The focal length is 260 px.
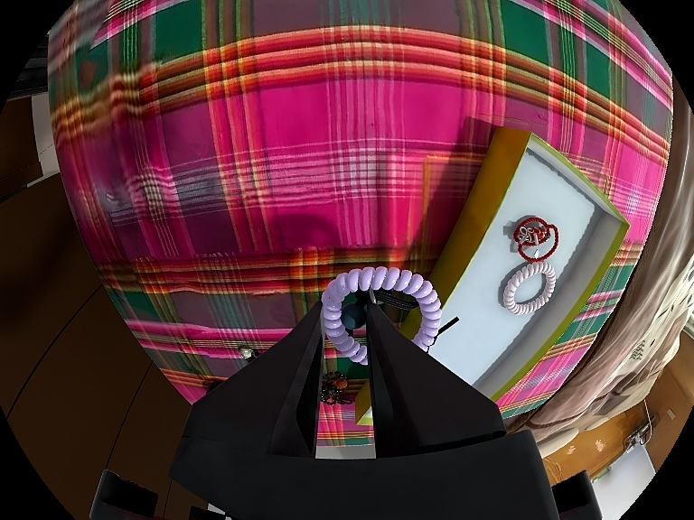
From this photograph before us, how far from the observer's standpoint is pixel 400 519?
0.083 feet

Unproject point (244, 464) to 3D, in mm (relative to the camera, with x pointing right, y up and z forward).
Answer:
(-17, -35, 32)

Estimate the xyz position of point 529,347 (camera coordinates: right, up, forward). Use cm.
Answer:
(19.0, -9.1, 21.4)

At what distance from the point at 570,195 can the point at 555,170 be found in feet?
0.10

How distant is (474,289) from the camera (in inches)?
7.19

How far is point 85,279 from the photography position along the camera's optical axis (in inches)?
19.80

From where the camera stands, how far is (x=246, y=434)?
3.6cm

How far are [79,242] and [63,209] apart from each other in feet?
0.38

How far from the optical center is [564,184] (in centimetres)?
13.8

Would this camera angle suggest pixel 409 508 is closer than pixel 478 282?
Yes

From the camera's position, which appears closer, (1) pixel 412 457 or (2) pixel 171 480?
(1) pixel 412 457

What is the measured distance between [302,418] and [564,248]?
0.752ft

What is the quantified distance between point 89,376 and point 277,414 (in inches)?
36.73

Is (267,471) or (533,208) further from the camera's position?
(533,208)

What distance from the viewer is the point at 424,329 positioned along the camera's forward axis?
112 mm

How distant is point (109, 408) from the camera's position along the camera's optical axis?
0.49 m

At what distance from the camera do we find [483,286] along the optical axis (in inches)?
7.16
